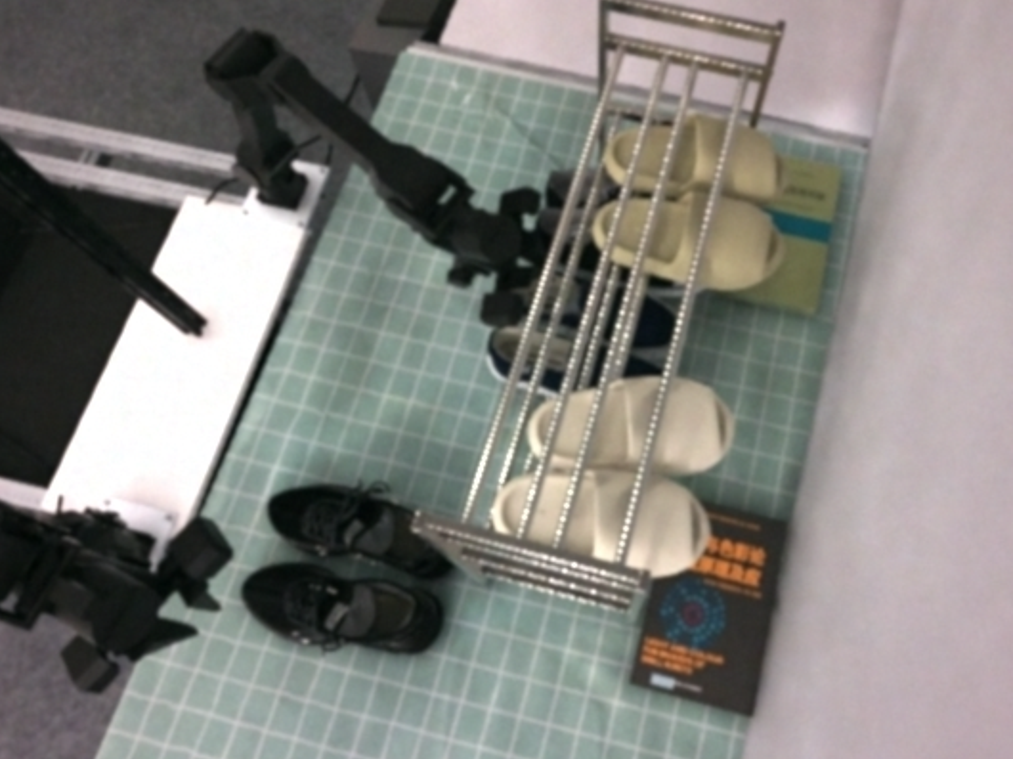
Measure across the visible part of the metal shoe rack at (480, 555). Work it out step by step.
True size ≈ 69.1 cm
Opposite edges: (523, 584), (665, 2)
Size in pixels = √((665 - 523)² + (584 - 2)²) = 599 px
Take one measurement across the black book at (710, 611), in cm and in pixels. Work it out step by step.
True size ≈ 25.7 cm
Opposite edges: (690, 701), (735, 508)
Size in pixels = √((735 - 690)² + (701 - 508)²) = 198 px
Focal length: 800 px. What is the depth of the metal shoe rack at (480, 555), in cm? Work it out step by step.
Depth = focal length × true size / size in pixels = 800 × 69.1 / 599 = 92.3 cm
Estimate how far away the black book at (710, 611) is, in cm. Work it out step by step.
Depth = focal length × true size / size in pixels = 800 × 25.7 / 198 = 103.8 cm
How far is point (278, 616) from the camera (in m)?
1.036
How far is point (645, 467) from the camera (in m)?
0.804
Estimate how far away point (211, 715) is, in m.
1.037
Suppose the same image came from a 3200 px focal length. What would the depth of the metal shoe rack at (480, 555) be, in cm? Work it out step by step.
Depth = focal length × true size / size in pixels = 3200 × 69.1 / 599 = 369.1 cm
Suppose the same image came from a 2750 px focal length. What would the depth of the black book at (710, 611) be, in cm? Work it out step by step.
Depth = focal length × true size / size in pixels = 2750 × 25.7 / 198 = 356.9 cm
